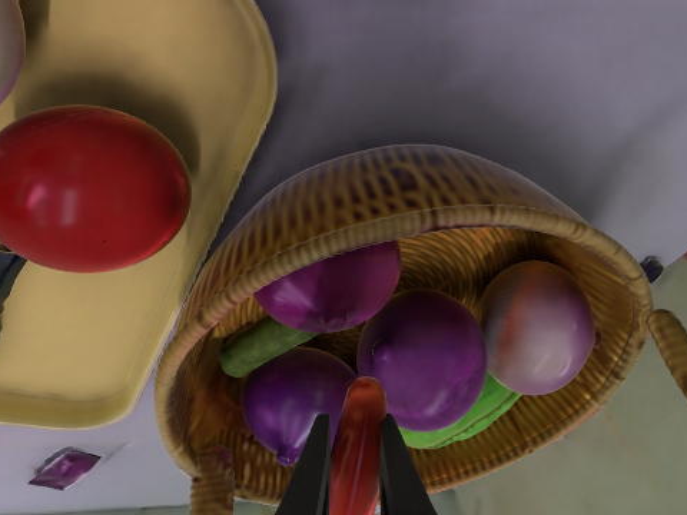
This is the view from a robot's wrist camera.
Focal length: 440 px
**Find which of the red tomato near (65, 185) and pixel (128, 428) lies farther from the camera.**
pixel (128, 428)

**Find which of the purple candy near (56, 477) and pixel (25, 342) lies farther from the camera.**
the purple candy near (56, 477)

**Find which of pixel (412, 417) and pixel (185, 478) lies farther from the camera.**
pixel (185, 478)

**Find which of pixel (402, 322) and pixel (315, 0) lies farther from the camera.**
pixel (402, 322)

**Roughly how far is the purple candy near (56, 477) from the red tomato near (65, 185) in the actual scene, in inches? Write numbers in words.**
thirteen inches

